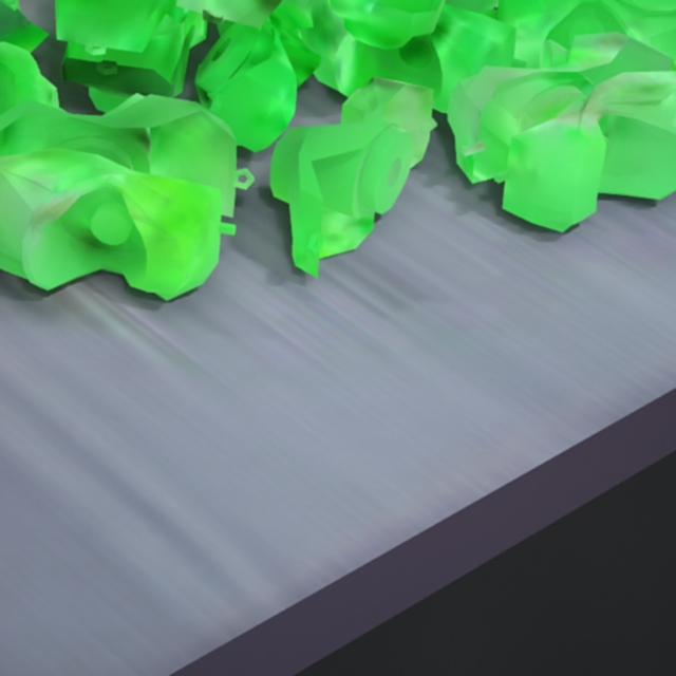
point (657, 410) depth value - 20.6 inches.
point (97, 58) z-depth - 23.3 inches.
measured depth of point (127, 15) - 22.1 inches.
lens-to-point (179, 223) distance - 20.4 inches.
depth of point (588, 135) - 21.7 inches.
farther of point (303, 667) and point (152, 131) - Point (152, 131).
